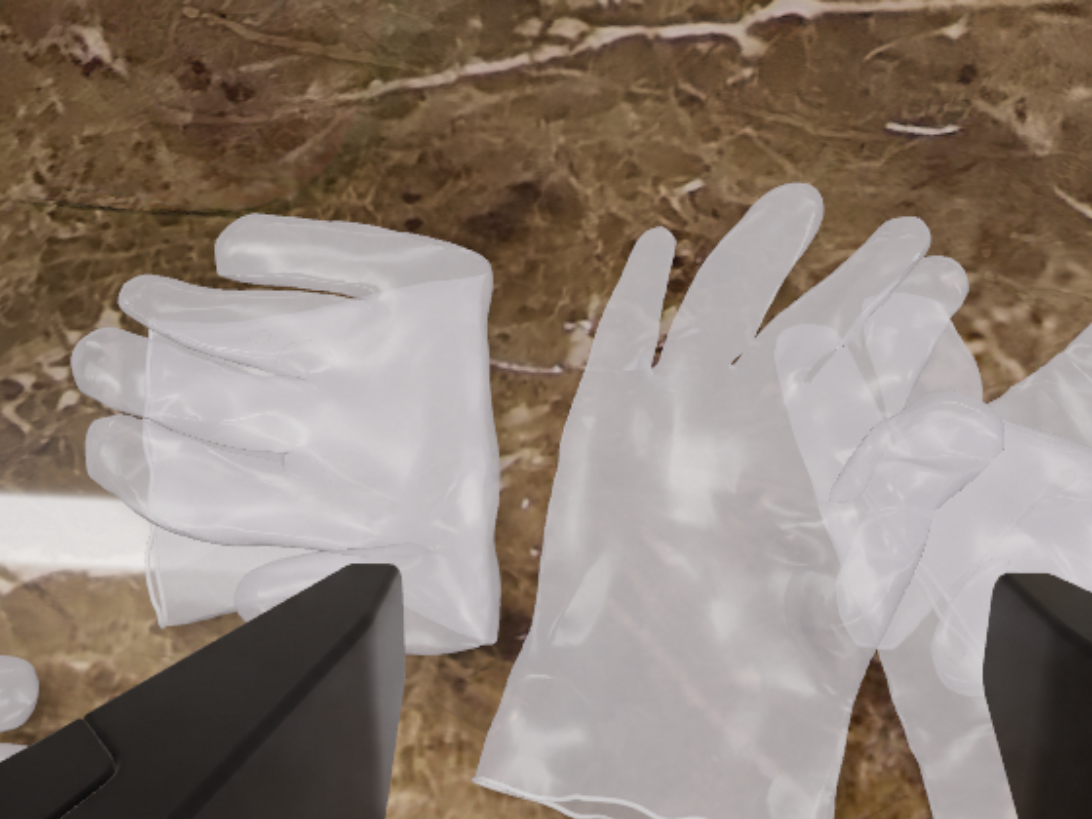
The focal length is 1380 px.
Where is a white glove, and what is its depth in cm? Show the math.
Location: (316, 408)
Edge pixels: (85, 437), (494, 431)
Size in the image = √((494 - 85)² + (437 - 431)²) = 409 px
Physical size ≈ 12.3 cm
Depth = focal length × physical size / size in the image = 1380 × 12.3 / 409 = 41.5 cm
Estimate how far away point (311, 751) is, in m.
0.082
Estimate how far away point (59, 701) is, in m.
0.395
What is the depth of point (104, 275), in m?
0.461
